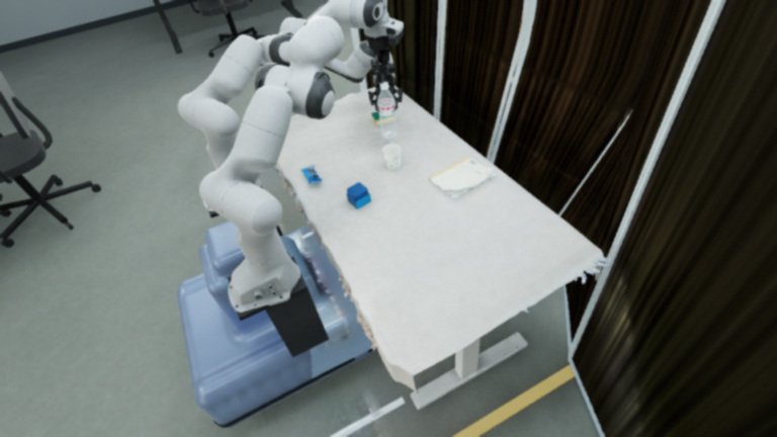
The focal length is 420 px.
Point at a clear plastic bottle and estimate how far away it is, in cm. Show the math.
Location: (385, 115)
Endpoints: (384, 90), (389, 138)
Apparent size = √((389 - 384)² + (138 - 90)²) = 48 px
Actual size ≈ 19.6 cm
Distance = focal length × actual size / apparent size = 420 × 19.6 / 48 = 171.5 cm
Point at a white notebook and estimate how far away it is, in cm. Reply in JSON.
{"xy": [459, 179], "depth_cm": 154.8}
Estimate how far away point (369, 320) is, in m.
1.19
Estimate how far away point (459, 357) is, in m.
1.63
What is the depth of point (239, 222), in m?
1.02
